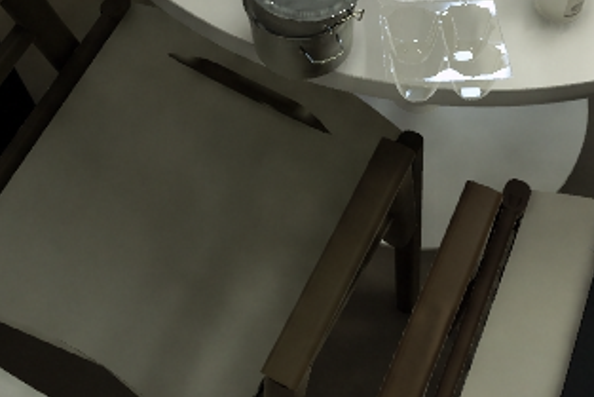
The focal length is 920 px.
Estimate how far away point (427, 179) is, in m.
1.55
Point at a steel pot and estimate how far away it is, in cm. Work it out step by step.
Position in the image: (321, 54)
Edges: (250, 27), (347, 55)
Apparent span = √((347 - 250)² + (55 - 27)²) = 101 px
Physical span ≈ 8.9 cm
Depth = focal length × physical span / apparent span = 920 × 8.9 / 101 = 81.1 cm
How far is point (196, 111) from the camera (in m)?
1.17
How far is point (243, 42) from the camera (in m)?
0.82
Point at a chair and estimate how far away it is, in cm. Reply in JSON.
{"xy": [500, 384], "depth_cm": 100.6}
